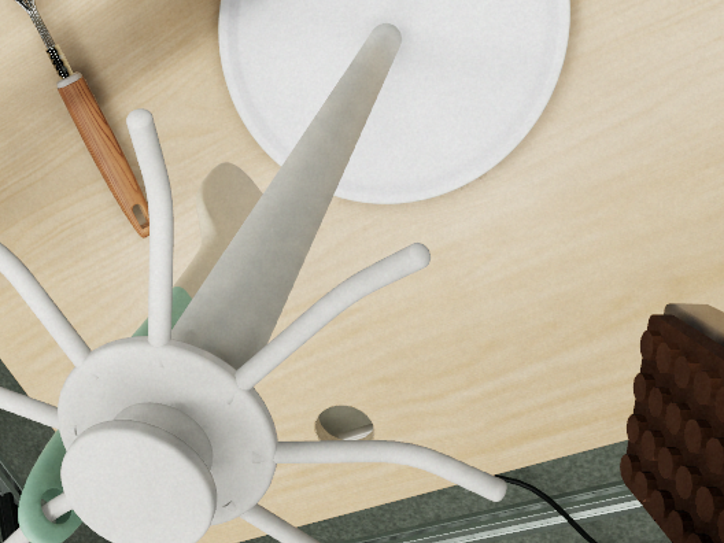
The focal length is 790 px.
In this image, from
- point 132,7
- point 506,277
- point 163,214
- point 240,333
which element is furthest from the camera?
point 506,277

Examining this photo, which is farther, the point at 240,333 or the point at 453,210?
the point at 453,210

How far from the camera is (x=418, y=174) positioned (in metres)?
0.533

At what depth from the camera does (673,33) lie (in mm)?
494

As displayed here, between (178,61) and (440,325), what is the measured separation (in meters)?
0.262

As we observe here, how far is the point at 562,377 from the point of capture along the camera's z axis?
59.9cm

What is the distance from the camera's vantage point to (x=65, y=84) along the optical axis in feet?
1.683

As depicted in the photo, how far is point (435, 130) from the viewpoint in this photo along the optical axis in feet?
1.705

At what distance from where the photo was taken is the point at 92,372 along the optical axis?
0.129m

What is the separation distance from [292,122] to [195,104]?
7.0cm

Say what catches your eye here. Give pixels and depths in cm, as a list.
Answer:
- whisk (95, 140): 53.0 cm
- white stand (366, 69): 37.6 cm

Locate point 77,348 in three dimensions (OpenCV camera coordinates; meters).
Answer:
(-0.048, 0.013, 0.129)

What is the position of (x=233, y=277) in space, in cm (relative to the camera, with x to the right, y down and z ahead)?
(-2.9, 0.1, 17.2)

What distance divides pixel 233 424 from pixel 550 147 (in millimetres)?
434

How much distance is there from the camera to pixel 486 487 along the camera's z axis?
129 millimetres

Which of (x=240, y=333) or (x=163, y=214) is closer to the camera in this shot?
(x=163, y=214)

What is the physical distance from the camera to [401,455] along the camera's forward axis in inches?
5.32

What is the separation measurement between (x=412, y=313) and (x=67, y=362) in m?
0.294
